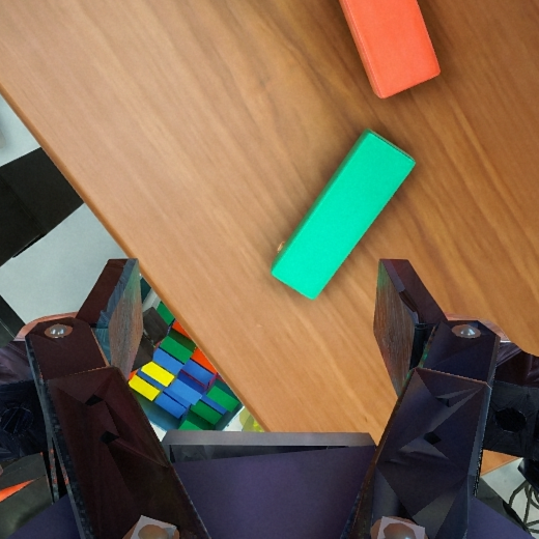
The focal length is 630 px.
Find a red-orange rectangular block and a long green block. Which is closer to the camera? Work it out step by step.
Red-orange rectangular block: pixel (387, 32), depth ≈ 27.5 cm
Long green block: pixel (372, 153), depth ≈ 30.8 cm
Depths: 27.5 < 30.8
Closer to the camera: red-orange rectangular block
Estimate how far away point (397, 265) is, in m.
0.149
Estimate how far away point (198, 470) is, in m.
0.084
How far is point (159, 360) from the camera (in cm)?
116.8
